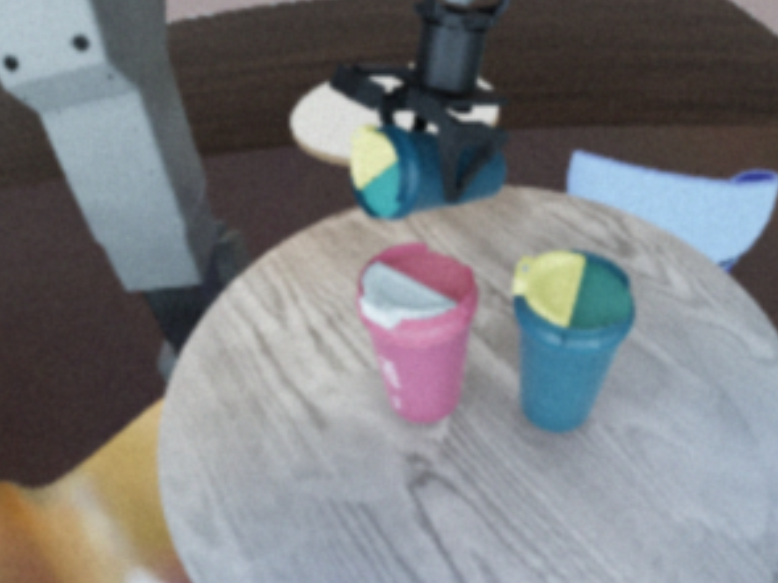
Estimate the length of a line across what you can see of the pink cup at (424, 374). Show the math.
Physical span ≈ 6.2 cm
Edges: (382, 379), (464, 370)
Apparent span = √((464 − 382)² + (379 − 370)²) = 82 px
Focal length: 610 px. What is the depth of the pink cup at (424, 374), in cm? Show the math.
Depth = focal length × physical span ÷ apparent span = 610 × 6.2 ÷ 82 = 46.1 cm
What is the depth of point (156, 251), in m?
1.010
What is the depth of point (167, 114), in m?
0.906
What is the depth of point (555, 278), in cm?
41.5
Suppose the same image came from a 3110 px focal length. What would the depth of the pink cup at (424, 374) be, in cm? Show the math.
Depth = focal length × physical span ÷ apparent span = 3110 × 6.2 ÷ 82 = 235.1 cm
